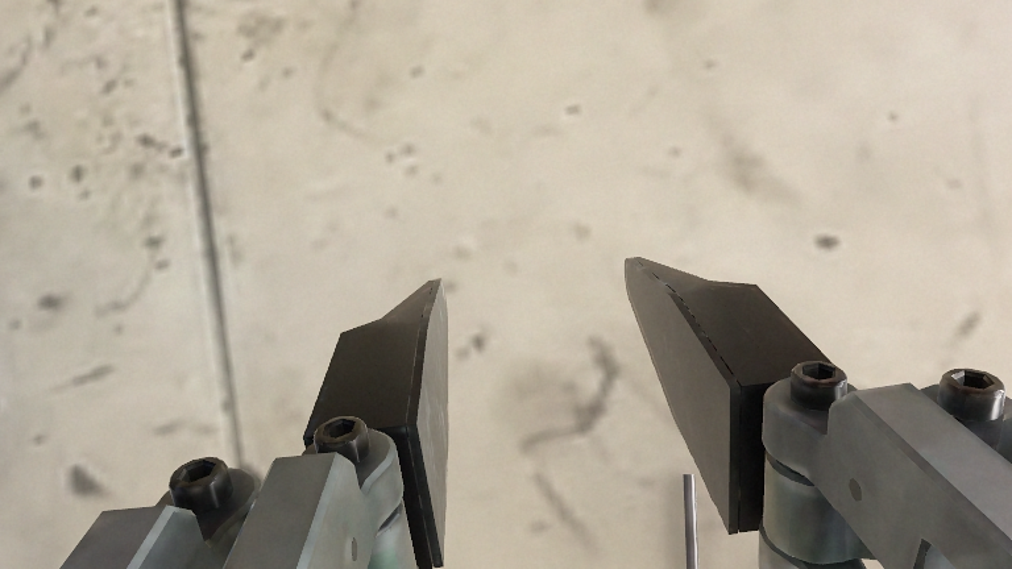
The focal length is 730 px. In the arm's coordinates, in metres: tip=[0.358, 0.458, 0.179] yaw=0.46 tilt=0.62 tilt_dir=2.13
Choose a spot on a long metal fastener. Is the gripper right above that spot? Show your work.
Long metal fastener: at (688, 499)
Where the gripper would land: (549, 349)
Offset right in the picture ≈ 0.036 m
Offset up in the picture ≈ -0.050 m
Picture right, in the arm's axes = (cos(yaw), sin(yaw)) = (cos(0.46), sin(0.46)) = (0.896, 0.444)
Picture up, in the arm's axes = (-sin(yaw), cos(yaw)) = (-0.444, 0.896)
Move = offset right * picture right + offset up * picture up = 0.036 * (0.896, 0.444) + (-0.050) * (-0.444, 0.896) = (0.054, -0.029) m
Target = tip + move = (0.358, 0.458) + (0.054, -0.029) = (0.412, 0.429) m
Length of the move = sqrt(0.054^2 + (-0.029)^2) = 0.061 m
Lined up (within 0.02 m)? 0.061 >= 0.02, so no
